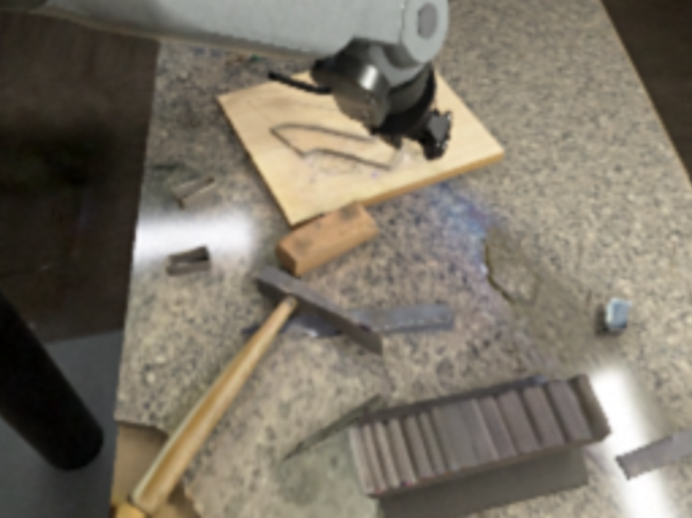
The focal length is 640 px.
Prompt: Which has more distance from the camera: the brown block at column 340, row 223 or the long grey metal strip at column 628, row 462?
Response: the brown block

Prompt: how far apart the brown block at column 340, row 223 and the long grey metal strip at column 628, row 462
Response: 427 mm

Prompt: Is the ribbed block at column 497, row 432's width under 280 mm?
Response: yes

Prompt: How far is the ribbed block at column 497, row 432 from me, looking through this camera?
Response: 608 mm

